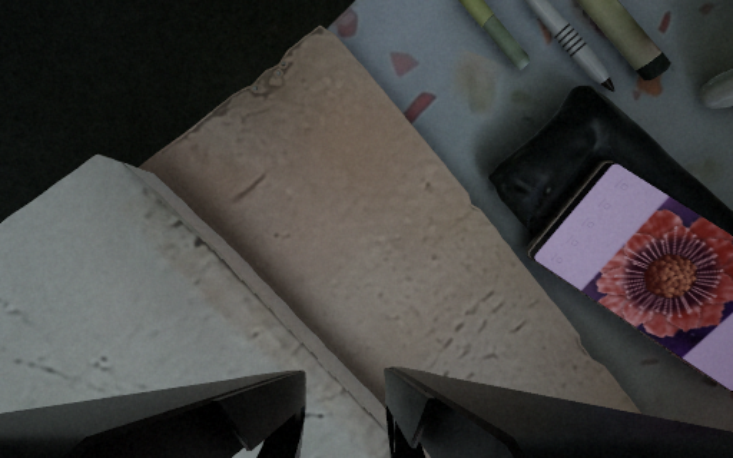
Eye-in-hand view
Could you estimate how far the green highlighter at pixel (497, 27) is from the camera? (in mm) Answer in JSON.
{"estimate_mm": 197}
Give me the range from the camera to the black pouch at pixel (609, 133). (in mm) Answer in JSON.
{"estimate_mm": 176}
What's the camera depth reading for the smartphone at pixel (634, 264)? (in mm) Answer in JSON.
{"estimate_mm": 180}
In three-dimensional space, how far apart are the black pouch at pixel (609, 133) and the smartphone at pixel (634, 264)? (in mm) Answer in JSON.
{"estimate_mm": 77}
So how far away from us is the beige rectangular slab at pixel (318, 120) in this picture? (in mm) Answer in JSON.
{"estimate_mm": 173}
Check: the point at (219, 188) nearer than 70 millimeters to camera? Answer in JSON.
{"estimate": false}
